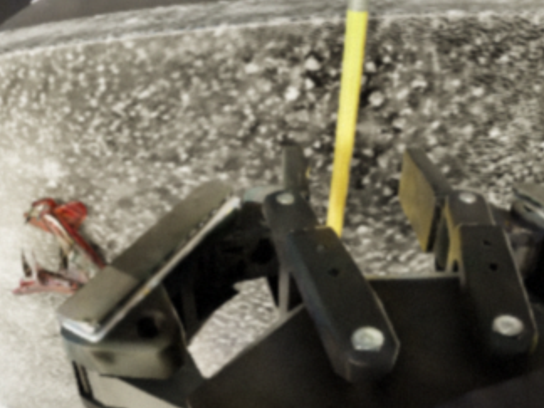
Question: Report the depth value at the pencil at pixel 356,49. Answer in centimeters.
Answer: 16 cm

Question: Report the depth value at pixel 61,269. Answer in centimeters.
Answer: 23 cm

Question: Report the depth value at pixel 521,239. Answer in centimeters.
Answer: 12 cm

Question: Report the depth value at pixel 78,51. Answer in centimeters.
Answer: 17 cm

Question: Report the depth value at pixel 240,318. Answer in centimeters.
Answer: 28 cm

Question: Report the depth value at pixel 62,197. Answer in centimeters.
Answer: 22 cm

